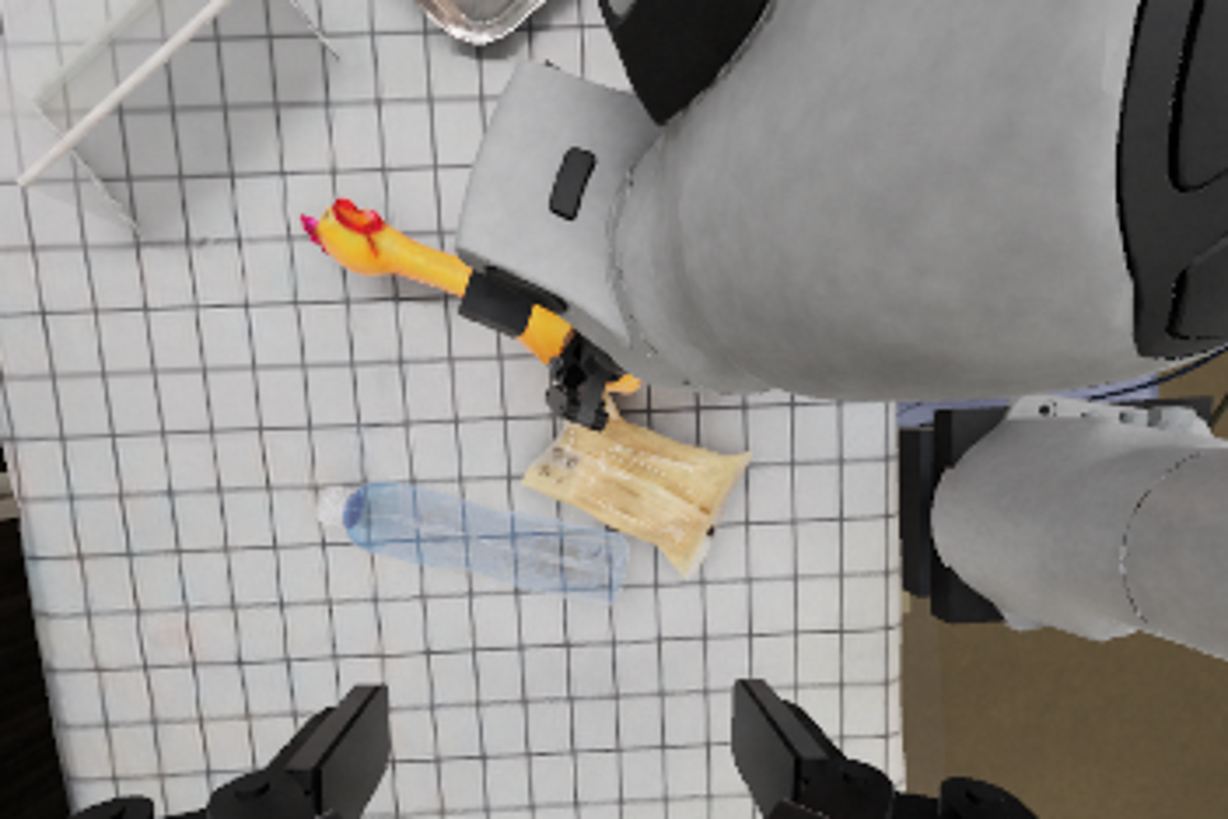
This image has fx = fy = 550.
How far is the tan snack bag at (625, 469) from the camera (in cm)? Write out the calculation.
True span ≈ 14.2 cm
Endpoints: (559, 436), (721, 517)
Span in pixels = √((721 - 559)² + (517 - 436)²) = 181 px
Depth = focal length · true span / span in pixels = 550 · 14.2 / 181 = 43.1 cm
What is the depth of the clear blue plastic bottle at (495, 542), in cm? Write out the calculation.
True span ≈ 20.6 cm
Endpoints: (343, 508), (626, 572)
Span in pixels = √((626 - 343)² + (572 - 508)²) = 290 px
Depth = focal length · true span / span in pixels = 550 · 20.6 / 290 = 39.1 cm
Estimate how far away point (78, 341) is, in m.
0.424
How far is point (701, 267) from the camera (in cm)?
12.2
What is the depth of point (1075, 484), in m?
0.335
